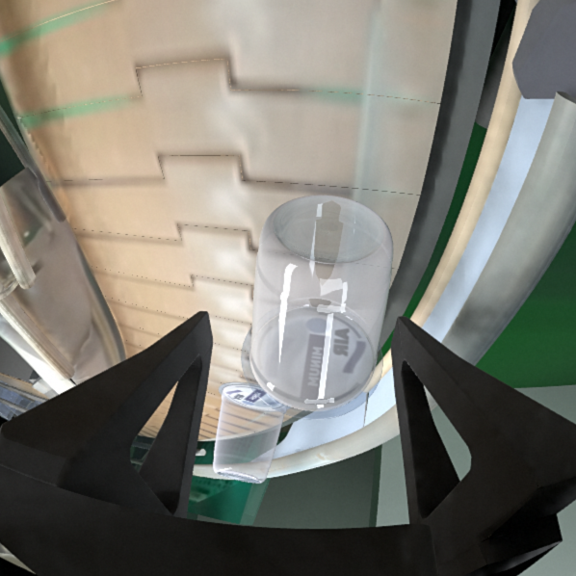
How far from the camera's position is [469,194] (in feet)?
0.396

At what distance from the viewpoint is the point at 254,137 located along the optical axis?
0.391 feet

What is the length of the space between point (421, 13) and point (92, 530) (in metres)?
0.133

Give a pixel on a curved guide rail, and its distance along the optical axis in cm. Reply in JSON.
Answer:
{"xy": [553, 107], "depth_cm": 5.2}

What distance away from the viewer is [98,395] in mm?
60

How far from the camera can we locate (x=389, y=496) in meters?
1.625

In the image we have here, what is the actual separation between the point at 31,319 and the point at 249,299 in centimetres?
13.0

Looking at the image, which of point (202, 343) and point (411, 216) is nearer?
point (202, 343)

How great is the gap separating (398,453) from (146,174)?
78.86 inches

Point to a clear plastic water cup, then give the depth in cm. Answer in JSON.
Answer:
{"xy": [332, 257], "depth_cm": 10.8}

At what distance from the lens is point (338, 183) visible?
0.423 ft

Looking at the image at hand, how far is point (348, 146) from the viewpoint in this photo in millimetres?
116

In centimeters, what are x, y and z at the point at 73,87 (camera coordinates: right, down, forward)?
(-8.5, -7.7, 10.8)

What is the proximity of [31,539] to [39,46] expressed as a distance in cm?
15.4

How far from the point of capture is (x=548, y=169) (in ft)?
0.195

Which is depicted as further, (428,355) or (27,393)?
(27,393)

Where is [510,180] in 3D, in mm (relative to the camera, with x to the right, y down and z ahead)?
(69, -33, 94)

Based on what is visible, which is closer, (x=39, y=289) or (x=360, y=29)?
(x=360, y=29)

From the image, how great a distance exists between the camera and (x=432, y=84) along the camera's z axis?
0.092 m
